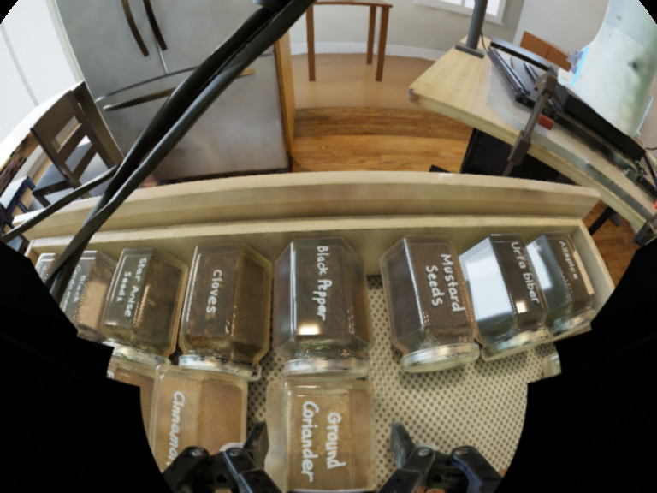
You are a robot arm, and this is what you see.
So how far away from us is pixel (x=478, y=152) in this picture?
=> 0.784 m
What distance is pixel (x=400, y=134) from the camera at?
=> 1.674 m
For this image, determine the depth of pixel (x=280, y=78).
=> 1.127 m
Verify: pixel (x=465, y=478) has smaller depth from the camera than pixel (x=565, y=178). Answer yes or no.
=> yes
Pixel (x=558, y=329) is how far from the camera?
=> 0.177 m
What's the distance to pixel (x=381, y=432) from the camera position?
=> 0.183 m
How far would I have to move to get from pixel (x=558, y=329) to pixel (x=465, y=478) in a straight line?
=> 0.171 m
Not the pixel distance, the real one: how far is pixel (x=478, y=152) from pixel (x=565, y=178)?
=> 0.412 m
